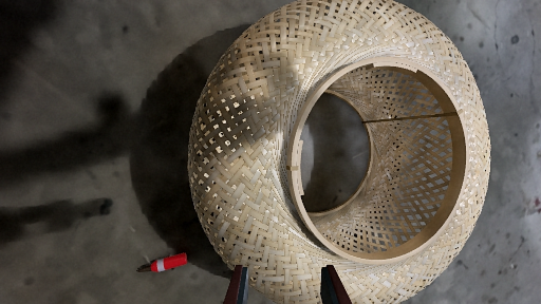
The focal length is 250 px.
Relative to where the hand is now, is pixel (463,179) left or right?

Pixel (463,179)? right.

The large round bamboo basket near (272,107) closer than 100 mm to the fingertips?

No

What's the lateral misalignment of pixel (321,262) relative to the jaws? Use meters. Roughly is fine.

I'd say 0.05 m right.

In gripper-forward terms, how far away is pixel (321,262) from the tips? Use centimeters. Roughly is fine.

Around 12 cm to go.

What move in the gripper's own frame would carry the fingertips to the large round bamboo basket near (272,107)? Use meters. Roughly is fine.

Move 0.01 m left, 0.10 m up and 0.13 m forward.

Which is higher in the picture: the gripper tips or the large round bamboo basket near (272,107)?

In the picture, the large round bamboo basket near (272,107) appears higher than the gripper tips.

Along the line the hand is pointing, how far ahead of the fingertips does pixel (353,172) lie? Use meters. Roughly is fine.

It's 0.33 m.

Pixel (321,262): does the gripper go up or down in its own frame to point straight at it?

For pointing at pixel (321,262), the required vertical shift in gripper coordinates is down.

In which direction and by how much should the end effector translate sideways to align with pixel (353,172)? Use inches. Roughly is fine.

6 in right to line up with pixel (353,172).

